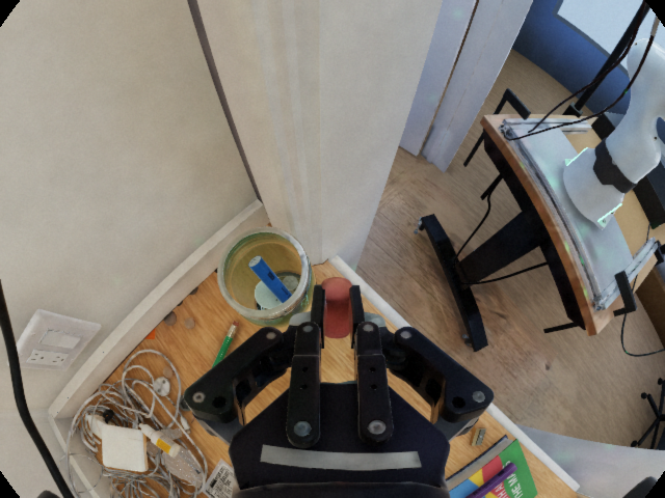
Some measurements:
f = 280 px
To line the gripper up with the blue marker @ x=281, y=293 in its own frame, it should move 66 mm to the left and 88 mm down.
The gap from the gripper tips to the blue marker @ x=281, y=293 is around 166 mm.
